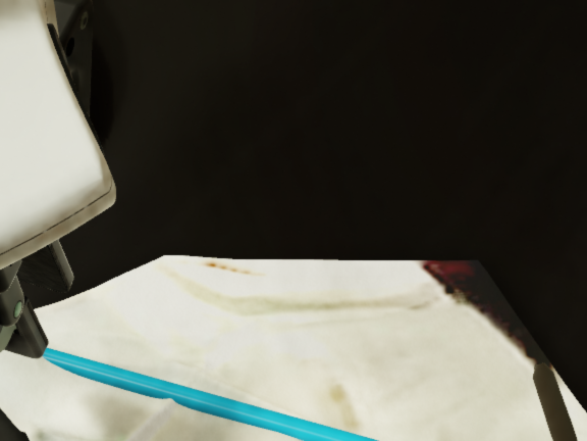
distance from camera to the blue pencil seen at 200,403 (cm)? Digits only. 69.3
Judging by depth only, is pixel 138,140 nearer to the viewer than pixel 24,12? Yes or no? no
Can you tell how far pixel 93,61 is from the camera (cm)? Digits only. 82.3
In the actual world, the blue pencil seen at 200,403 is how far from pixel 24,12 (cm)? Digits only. 25.7
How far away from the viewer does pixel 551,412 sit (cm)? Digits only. 57.4
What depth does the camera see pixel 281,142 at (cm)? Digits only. 79.2
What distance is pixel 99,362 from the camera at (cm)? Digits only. 70.4
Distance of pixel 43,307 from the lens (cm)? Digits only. 72.4
